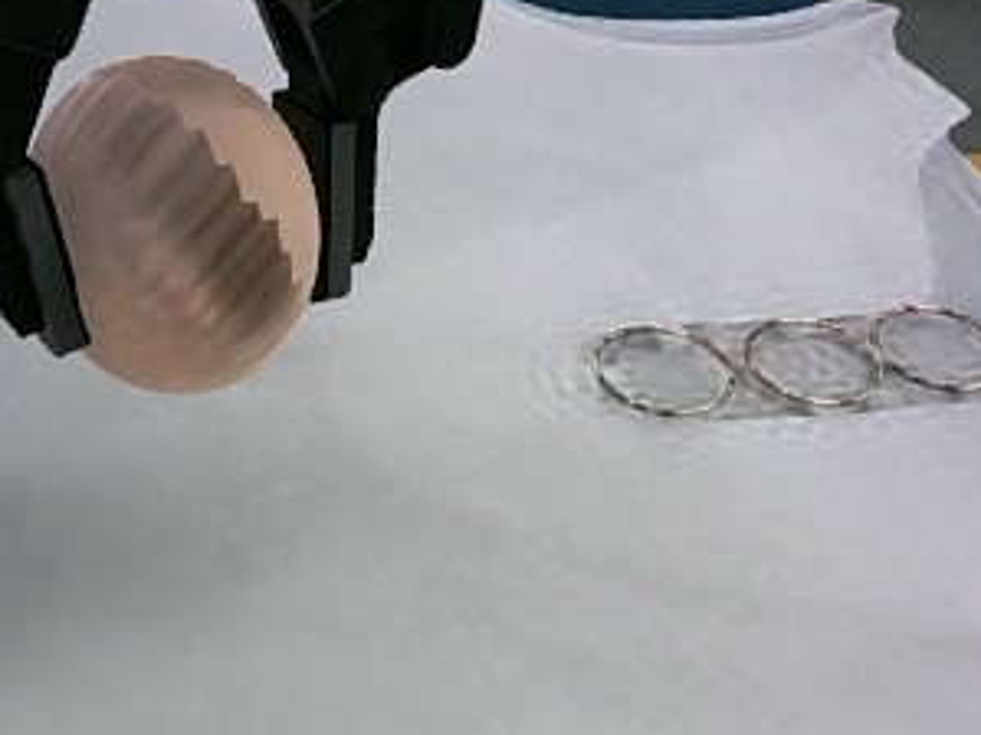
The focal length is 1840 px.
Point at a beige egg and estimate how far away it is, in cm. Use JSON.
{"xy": [221, 218], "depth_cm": 31.9}
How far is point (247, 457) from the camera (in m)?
0.426
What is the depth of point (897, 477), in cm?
44.0
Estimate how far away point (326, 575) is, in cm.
39.9
